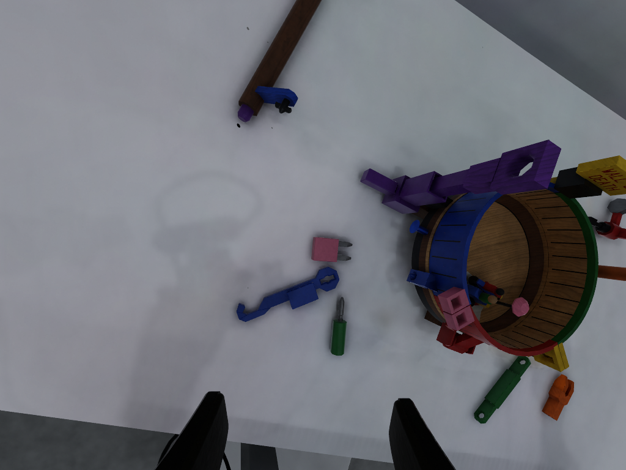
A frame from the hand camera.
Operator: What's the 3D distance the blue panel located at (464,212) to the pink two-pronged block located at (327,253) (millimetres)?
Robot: 162
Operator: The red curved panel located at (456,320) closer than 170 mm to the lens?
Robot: No
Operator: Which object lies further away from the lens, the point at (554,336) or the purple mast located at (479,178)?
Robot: point at (554,336)
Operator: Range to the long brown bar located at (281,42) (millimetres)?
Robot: 324
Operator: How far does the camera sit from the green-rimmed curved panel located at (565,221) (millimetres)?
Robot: 338
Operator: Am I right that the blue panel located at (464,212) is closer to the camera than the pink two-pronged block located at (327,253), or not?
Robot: Yes
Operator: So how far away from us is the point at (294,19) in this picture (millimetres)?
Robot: 328
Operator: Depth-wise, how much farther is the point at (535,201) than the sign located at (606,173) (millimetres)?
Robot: 87
